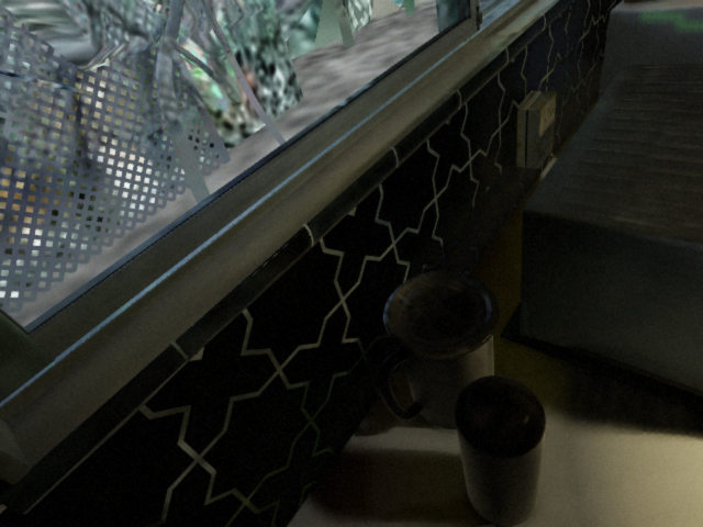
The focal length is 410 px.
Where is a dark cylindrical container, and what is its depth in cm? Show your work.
Pixel: (511, 451)
Opposite edges: (460, 451), (542, 451)
Span in pixels = 542 − 460 = 82 px
Real span ≈ 7.3 cm
Distance from the camera = focal length × real span ÷ span in pixels = 410 × 7.3 ÷ 82 = 36.5 cm
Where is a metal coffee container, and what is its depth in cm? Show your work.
Pixel: (471, 310)
Opposite edges: (383, 315), (499, 315)
Span in pixels = 499 − 383 = 116 px
Real span ≈ 13.1 cm
Distance from the camera = focal length × real span ÷ span in pixels = 410 × 13.1 ÷ 116 = 46.3 cm
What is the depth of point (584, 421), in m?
0.524
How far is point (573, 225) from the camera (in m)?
0.440
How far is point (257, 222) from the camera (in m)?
0.429
